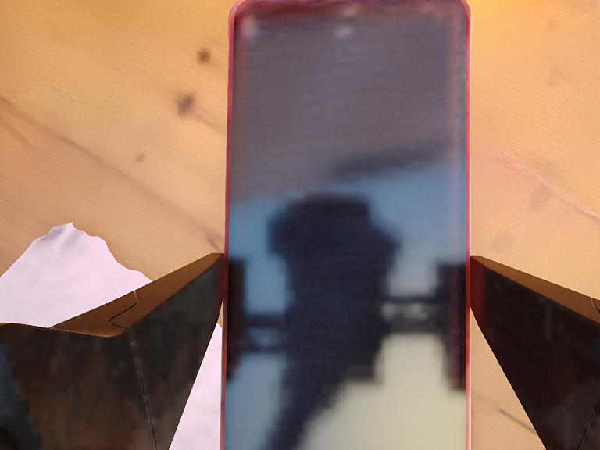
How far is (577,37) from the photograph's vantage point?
0.19 meters

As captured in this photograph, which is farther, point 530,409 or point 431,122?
point 431,122

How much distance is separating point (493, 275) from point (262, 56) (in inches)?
3.70

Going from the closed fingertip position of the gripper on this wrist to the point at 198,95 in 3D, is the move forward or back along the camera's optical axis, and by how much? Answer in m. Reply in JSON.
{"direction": "forward", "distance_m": 0.083}

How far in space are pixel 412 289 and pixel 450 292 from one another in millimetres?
11

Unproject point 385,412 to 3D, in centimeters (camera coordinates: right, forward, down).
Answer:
(2.6, 10.5, 5.6)

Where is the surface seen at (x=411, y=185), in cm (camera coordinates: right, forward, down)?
(3.4, 10.6, -1.2)

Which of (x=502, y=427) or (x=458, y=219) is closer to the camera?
(x=458, y=219)

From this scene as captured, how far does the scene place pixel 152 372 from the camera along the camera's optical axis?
7.0cm

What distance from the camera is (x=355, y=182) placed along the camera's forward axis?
10.7 centimetres

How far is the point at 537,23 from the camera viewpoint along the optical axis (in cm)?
19.1

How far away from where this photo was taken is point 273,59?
11.0 centimetres

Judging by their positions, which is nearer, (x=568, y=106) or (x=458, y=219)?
(x=458, y=219)

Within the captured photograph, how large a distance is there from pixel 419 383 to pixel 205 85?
0.18 metres

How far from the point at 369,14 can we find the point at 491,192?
12.9 centimetres

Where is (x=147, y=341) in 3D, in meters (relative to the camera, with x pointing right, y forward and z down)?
(-0.030, 0.067, 0.022)

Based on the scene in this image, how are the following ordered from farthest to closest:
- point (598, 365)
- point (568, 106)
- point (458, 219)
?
point (568, 106) > point (458, 219) > point (598, 365)

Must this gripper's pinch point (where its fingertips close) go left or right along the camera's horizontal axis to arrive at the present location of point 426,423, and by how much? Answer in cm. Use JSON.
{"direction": "right", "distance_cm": 2.5}

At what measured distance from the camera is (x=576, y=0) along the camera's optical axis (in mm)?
190

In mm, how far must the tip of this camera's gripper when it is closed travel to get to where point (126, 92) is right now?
165

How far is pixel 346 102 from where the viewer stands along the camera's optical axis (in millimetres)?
108

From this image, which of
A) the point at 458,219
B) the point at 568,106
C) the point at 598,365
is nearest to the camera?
the point at 598,365

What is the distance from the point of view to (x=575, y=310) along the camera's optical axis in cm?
7.0

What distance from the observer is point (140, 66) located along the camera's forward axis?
0.20 m

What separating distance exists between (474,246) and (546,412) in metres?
0.13

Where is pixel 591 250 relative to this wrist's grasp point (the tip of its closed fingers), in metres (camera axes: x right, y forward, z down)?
(0.150, 0.080, 0.000)

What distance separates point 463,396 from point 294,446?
0.05 meters
